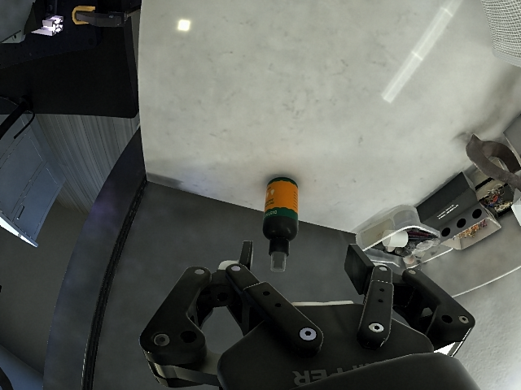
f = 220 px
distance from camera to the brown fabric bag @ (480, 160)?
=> 18.5 cm.
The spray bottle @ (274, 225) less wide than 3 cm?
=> No.
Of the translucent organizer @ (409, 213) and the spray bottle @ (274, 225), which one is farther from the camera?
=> The translucent organizer.
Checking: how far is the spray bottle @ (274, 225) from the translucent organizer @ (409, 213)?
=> 23.9 cm.
